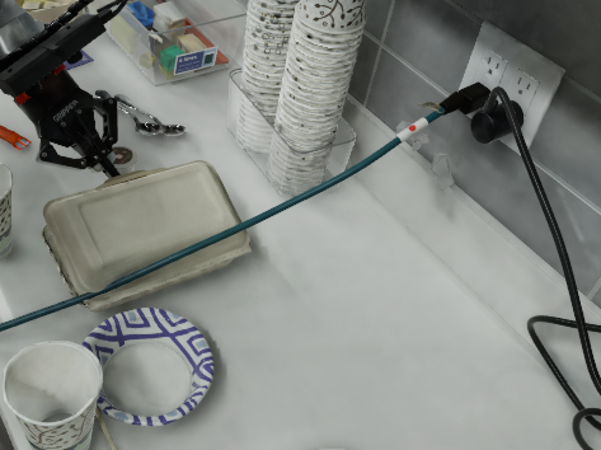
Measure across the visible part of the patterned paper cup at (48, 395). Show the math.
Real size: about 8.4 cm
Edge pixels: (2, 395), (97, 395)
Size in pixels = 97 - 2 = 95 px
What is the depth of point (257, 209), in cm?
101.2
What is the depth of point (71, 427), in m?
0.644
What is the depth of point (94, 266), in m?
0.800
